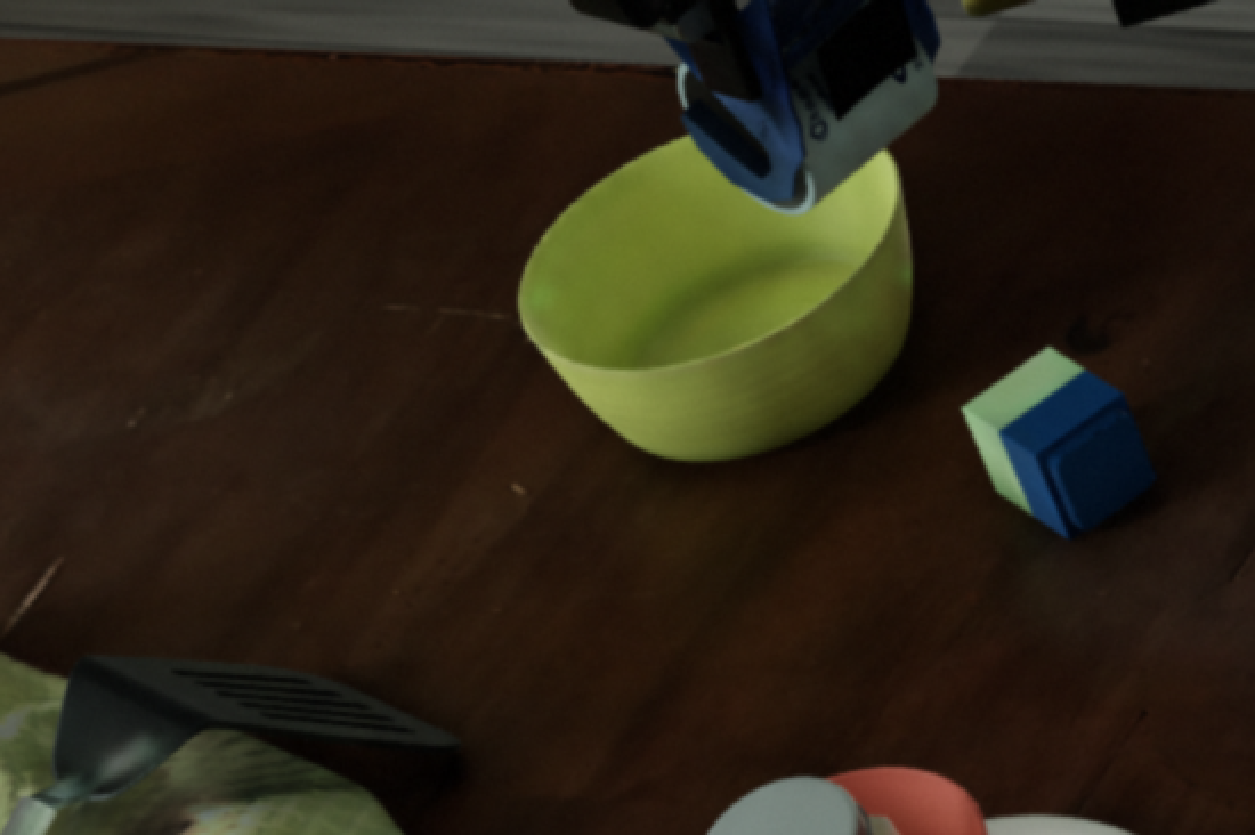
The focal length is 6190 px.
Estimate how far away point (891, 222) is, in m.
1.794
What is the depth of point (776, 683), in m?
1.735
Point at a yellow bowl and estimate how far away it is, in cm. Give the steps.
Position in the image: (708, 306)
Edges: (520, 286), (910, 313)
Span in the image = sqrt((910 - 520)^2 + (313 - 286)^2) = 391 px
Actual span: about 12.0 cm
Depth = focal length * actual span / span in the image = 6190 * 12.0 / 391 = 190.0 cm
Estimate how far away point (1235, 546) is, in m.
1.708
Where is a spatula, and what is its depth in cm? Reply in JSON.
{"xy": [117, 717], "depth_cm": 172.4}
